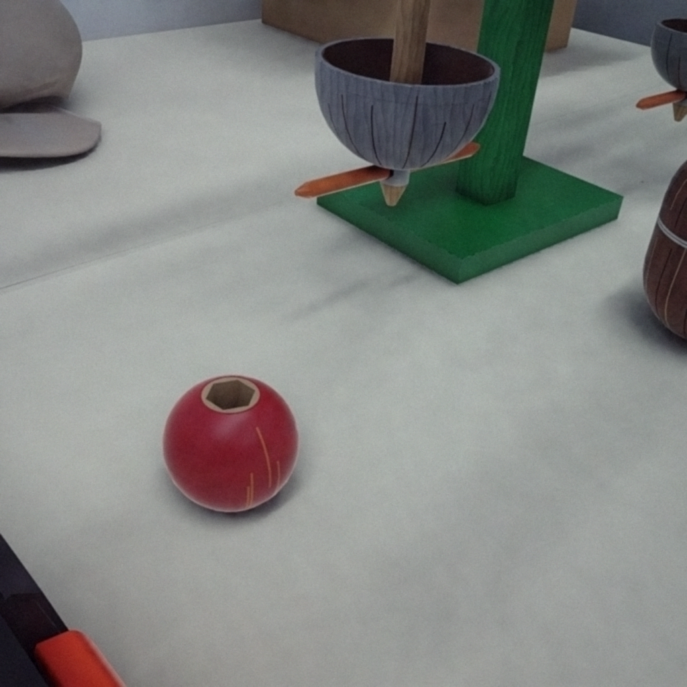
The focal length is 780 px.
Determine whether pixel (96, 56) or the orange rod seen at (327, 183) is closer to the camera. Answer: Of the orange rod seen at (327, 183) and pixel (96, 56), the one nearer the lens is the orange rod seen at (327, 183).
Determine whether the red ball seen at (233, 436) or the large grey bowl seen at (448, 98) is closer to the camera. Answer: Of the large grey bowl seen at (448, 98) and the red ball seen at (233, 436), the one nearer the lens is the red ball.
Determine whether pixel (634, 251) or pixel (617, 645) is closer to the camera. Answer: Of pixel (617, 645) and pixel (634, 251), the one nearer the lens is pixel (617, 645).
Determine whether pixel (435, 209) or pixel (319, 583) is closer to the camera. Answer: Of pixel (319, 583) and pixel (435, 209), the one nearer the lens is pixel (319, 583).
Determine whether pixel (280, 192) or pixel (115, 394) is closer to the camera. Answer: Of pixel (115, 394) and pixel (280, 192), the one nearer the lens is pixel (115, 394).
